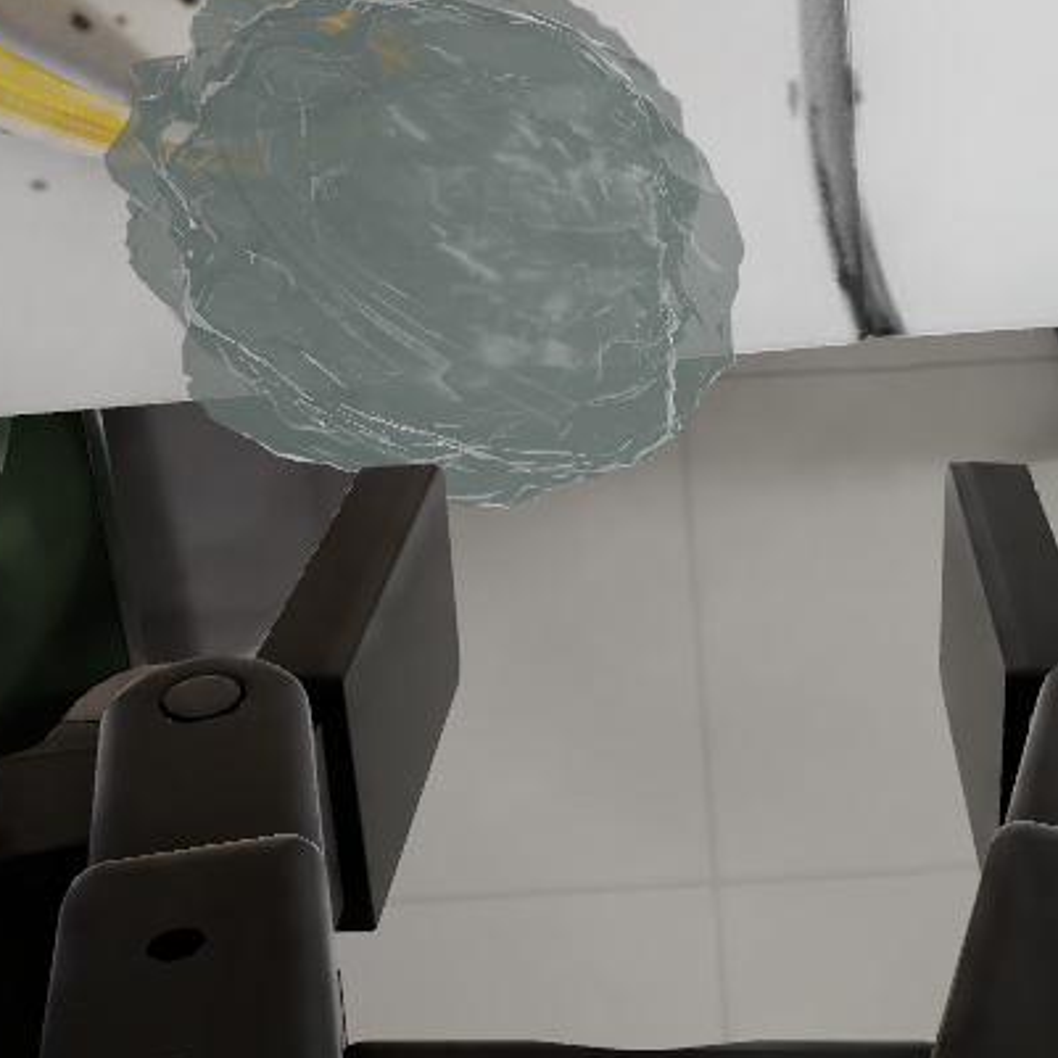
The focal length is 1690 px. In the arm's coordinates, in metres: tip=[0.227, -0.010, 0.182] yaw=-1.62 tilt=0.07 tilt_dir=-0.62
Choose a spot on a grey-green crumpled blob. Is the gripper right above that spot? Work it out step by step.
Grey-green crumpled blob: pixel (457, 151)
Where the gripper would land: (694, 172)
Offset right in the picture ≈ -0.045 m
Offset up in the picture ≈ 0.007 m
Picture right, in the arm's axes = (cos(yaw), sin(yaw)) = (cos(-1.62), sin(-1.62)) = (-0.049, -0.999)
Picture up, in the arm's axes = (-sin(yaw), cos(yaw)) = (0.999, -0.049)
Move = offset right × picture right + offset up × picture up = -0.045 × (-0.049, -0.999) + 0.007 × (0.999, -0.049) = (0.009, 0.045) m
Goal = tip + move = (0.227, -0.010) + (0.009, 0.045) = (0.236, 0.035) m
Length of the move = √(0.009² + 0.045²) = 0.046 m
Lined up (within 0.02 m)? 0.046 ≥ 0.02, so no
